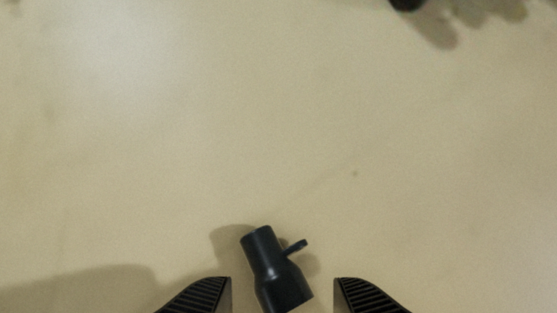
Find the depth of the black stepped cylinder at (272, 290). [millimetres] Digits only. Answer: 190
What margin of depth does the spot at pixel (258, 261) have over the spot at pixel (208, 300)? [millimetres] Digits only. Answer: 45
whats closer to the camera the spot at pixel (271, 259) or the spot at pixel (209, 290) Answer: spot at pixel (209, 290)
